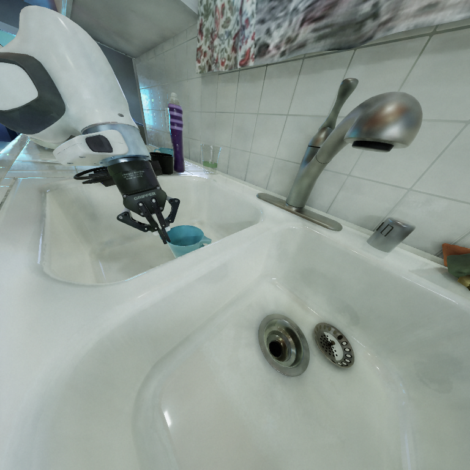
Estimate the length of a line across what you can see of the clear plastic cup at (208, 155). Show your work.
True span ≈ 11.5 cm
Endpoints: (205, 173), (211, 145)
Span in pixels = √((211 - 205)² + (173 - 145)²) = 29 px
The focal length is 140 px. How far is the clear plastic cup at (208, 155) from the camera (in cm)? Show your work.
Distance = focal length × true span / span in pixels = 140 × 11.5 / 29 = 55.5 cm
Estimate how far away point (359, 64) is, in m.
0.280
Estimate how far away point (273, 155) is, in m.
0.456
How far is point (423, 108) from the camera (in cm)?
24.6
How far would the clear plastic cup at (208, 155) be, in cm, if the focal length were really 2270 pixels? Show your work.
Distance = focal length × true span / span in pixels = 2270 × 11.5 / 29 = 900.2 cm
